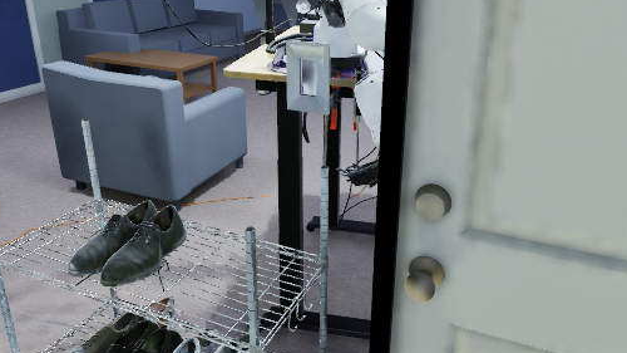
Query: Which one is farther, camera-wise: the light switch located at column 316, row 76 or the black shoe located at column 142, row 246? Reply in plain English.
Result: The black shoe is the more distant one.
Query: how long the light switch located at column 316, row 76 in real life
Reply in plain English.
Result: 4.9 inches or so.
